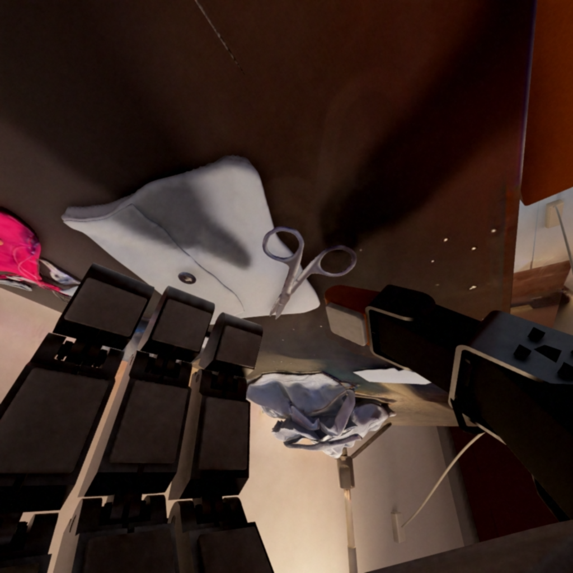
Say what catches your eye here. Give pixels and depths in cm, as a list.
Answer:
- small silver scissors [289,261]: 15.9 cm
- stand [346,483]: 51.0 cm

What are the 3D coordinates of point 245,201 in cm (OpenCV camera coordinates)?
(-2.1, -4.3, 12.6)

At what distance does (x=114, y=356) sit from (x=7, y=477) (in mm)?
50

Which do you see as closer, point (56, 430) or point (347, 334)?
point (56, 430)

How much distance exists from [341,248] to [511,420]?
0.102 metres

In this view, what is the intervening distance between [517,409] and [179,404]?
13.7cm

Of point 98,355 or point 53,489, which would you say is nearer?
point 53,489

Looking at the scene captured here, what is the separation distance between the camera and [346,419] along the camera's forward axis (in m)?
0.369

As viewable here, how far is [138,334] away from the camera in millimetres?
246

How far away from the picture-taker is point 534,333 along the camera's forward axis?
0.081 m

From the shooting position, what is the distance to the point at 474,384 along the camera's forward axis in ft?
0.321

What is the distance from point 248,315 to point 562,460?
194mm

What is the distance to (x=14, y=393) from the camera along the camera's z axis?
0.294 feet

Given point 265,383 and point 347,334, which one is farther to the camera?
point 265,383

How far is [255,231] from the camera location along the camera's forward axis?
144 millimetres

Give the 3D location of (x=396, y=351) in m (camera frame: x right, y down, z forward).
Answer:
(0.055, 0.032, 0.124)

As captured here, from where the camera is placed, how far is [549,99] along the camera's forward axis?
1.798ft

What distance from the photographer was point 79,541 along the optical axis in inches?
3.12
